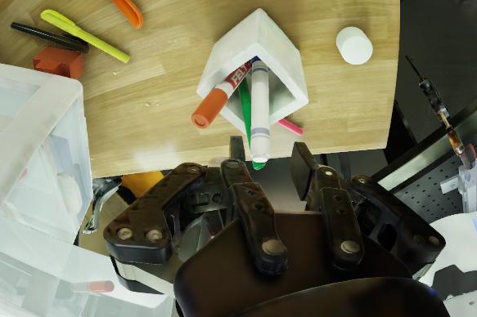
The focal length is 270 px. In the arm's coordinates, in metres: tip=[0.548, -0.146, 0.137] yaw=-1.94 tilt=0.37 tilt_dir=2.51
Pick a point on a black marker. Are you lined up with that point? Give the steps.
Black marker: at (61, 41)
Where the gripper would land: (268, 95)
Offset right in the image: about -0.252 m
Offset up in the image: about 0.011 m
Image right, in the arm's axes = (cos(yaw), sin(yaw)) = (cos(-1.94), sin(-1.94)) = (-0.361, -0.933)
Image up, in the arm's axes = (-sin(yaw), cos(yaw)) = (0.933, -0.361)
Move = offset right * image right + offset up * image up = -0.252 * (-0.361, -0.933) + 0.011 * (0.933, -0.361) = (0.101, 0.231) m
New position = tip + move = (0.548, -0.146) + (0.101, 0.231) = (0.649, 0.085) m
Length of the move = sqrt(0.101^2 + 0.231^2) = 0.252 m
Lined up (within 0.02 m)? 0.252 >= 0.02, so no
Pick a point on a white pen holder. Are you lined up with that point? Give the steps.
White pen holder: at (253, 32)
Where the gripper would land: (268, 95)
Offset right in the image: about -0.019 m
Offset up in the image: about 0.046 m
Image right, in the arm's axes = (cos(yaw), sin(yaw)) = (cos(-1.94), sin(-1.94)) = (-0.361, -0.933)
Image up, in the arm's axes = (-sin(yaw), cos(yaw)) = (0.933, -0.361)
Move = offset right * image right + offset up * image up = -0.019 * (-0.361, -0.933) + 0.046 * (0.933, -0.361) = (0.050, 0.001) m
New position = tip + move = (0.548, -0.146) + (0.050, 0.001) = (0.598, -0.145) m
Length of the move = sqrt(0.050^2 + 0.001^2) = 0.050 m
Lined up (within 0.02 m)? 0.050 >= 0.02, so no
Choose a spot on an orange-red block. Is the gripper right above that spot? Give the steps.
Orange-red block: at (47, 63)
Where the gripper would land: (268, 95)
Offset right in the image: about -0.262 m
Offset up in the image: about -0.006 m (measured parallel to the ground, though from here the point appears above the landing spot)
Image right, in the arm's axes = (cos(yaw), sin(yaw)) = (cos(-1.94), sin(-1.94)) = (-0.361, -0.933)
Image up, in the arm's axes = (-sin(yaw), cos(yaw)) = (0.933, -0.361)
Move = offset right * image right + offset up * image up = -0.262 * (-0.361, -0.933) + (-0.006) * (0.933, -0.361) = (0.089, 0.247) m
New position = tip + move = (0.548, -0.146) + (0.089, 0.247) = (0.637, 0.101) m
Length of the move = sqrt(0.089^2 + 0.247^2) = 0.263 m
Lined up (within 0.02 m)? 0.263 >= 0.02, so no
